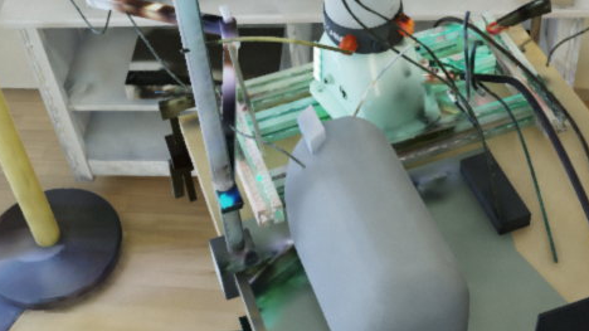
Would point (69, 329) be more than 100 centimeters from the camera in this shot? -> Yes.
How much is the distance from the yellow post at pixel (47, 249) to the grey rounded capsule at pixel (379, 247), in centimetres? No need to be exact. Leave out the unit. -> 141
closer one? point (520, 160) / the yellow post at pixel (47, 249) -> point (520, 160)
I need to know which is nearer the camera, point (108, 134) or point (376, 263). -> point (376, 263)
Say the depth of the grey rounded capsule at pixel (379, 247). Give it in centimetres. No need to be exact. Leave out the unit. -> 107
